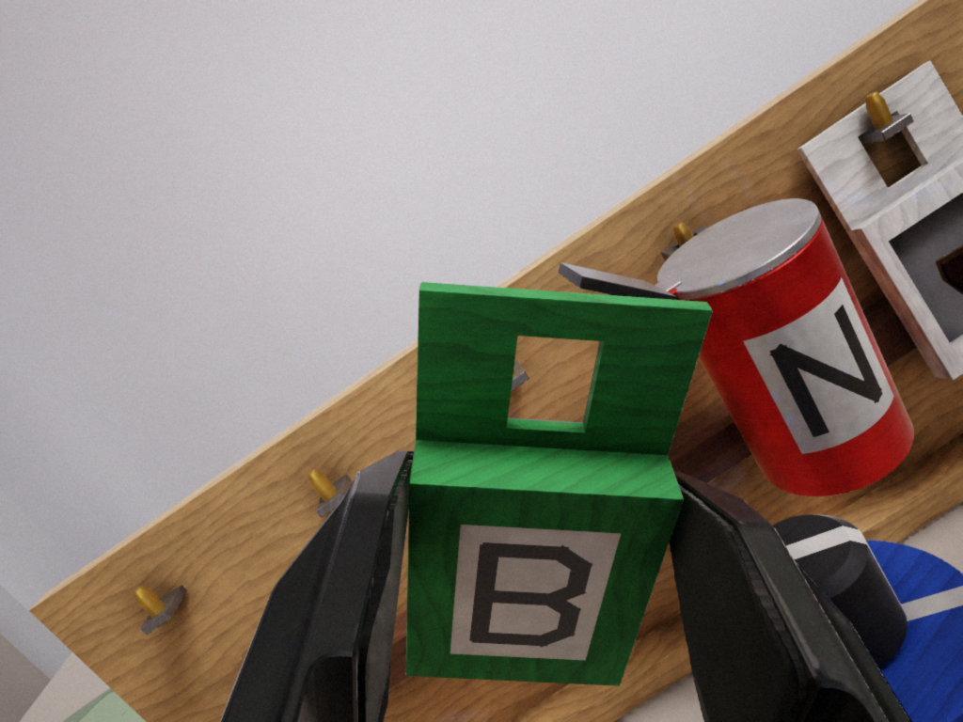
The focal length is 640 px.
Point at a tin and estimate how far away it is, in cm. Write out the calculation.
Location: (835, 431)
Edge pixels: (688, 240), (799, 495)
Span in pixels = √((799 − 688)² + (495 − 240)²) = 278 px
Actual span ≈ 7.8 cm
Depth = focal length × actual span / span in pixels = 640 × 7.8 / 278 = 18.0 cm
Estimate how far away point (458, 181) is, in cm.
138.3
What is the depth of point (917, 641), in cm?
11.4
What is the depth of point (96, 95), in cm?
125.9
